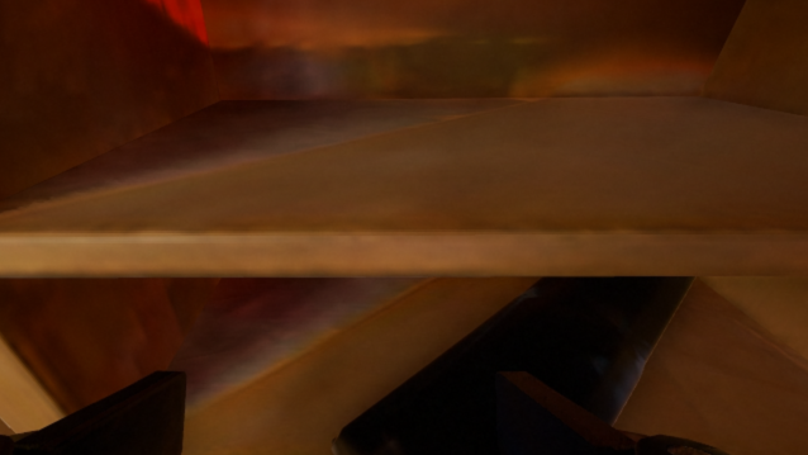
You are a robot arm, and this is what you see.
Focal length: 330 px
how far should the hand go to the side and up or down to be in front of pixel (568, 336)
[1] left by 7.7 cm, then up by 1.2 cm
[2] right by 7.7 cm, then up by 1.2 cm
2
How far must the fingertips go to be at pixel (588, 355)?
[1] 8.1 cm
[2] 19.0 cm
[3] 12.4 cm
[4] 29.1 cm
1
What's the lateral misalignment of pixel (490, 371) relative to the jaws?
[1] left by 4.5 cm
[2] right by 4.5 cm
2
